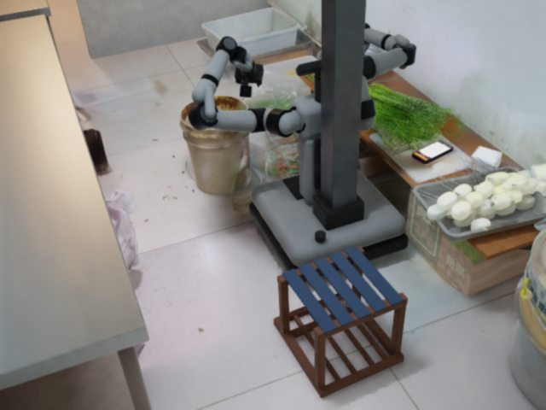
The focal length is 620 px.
Question: Report the depth value at the wooden stool near (340,319).
Answer: 1.82 m

Question: What's farther from the viewpoint: the point at (39,240) or the pale oval food near (507,182)?
Answer: The pale oval food near (507,182)

Question: i need the depth for the phone near (438,149)
Answer: 2.42 m

